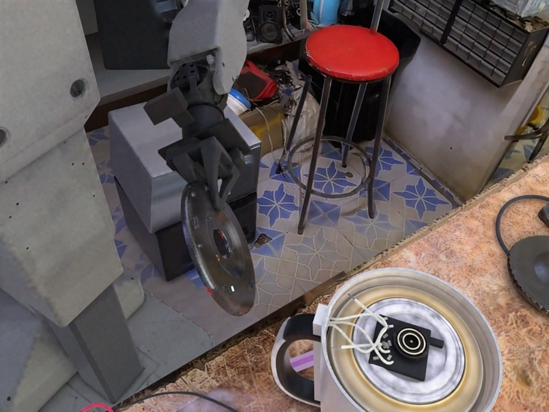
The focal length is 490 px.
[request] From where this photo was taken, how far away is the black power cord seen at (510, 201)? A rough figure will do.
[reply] 85 cm from the camera.
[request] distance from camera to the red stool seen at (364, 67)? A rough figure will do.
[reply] I'd estimate 159 cm.
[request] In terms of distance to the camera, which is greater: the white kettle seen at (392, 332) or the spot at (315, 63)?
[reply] My answer is the spot at (315, 63).
